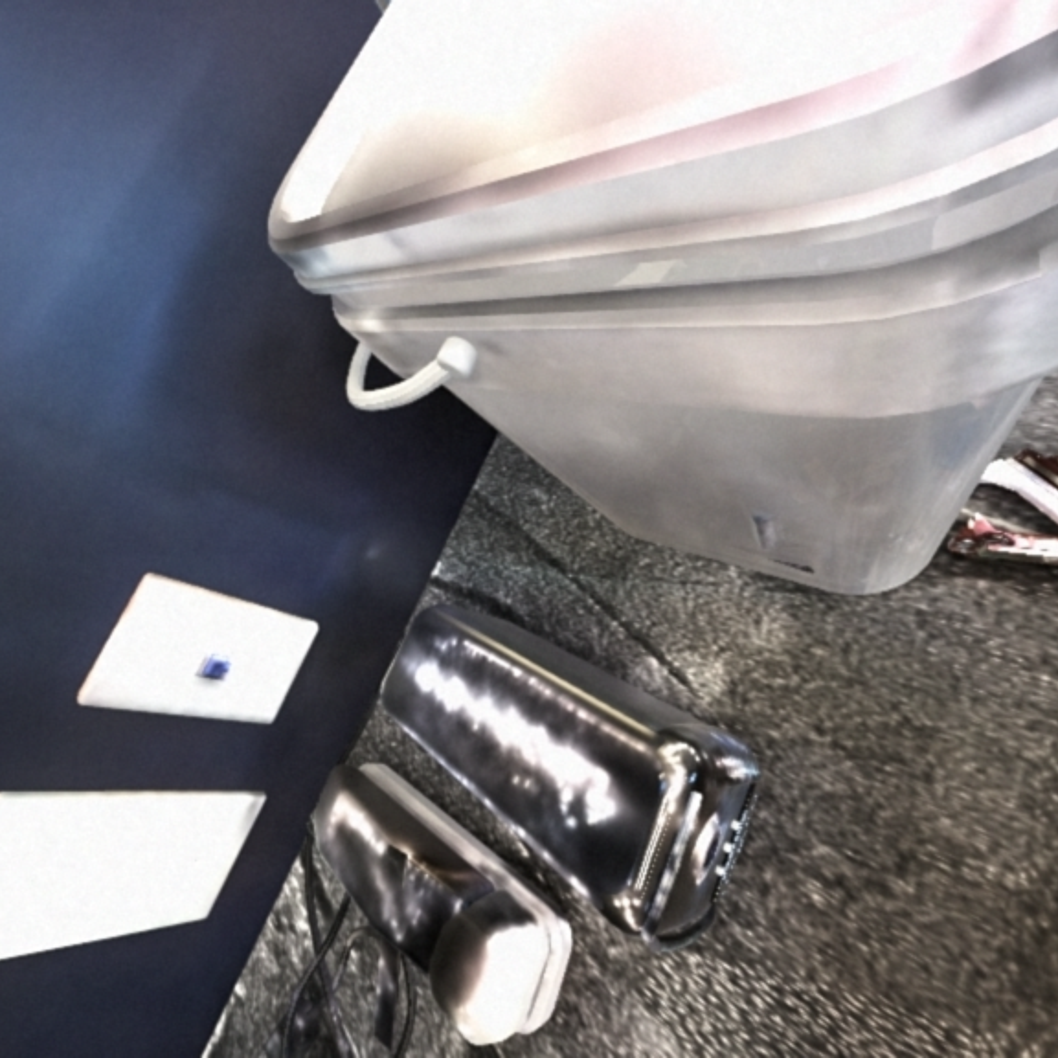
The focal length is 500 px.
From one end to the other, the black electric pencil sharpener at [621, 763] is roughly 17.4 cm.
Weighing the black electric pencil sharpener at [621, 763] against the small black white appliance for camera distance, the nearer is the black electric pencil sharpener.
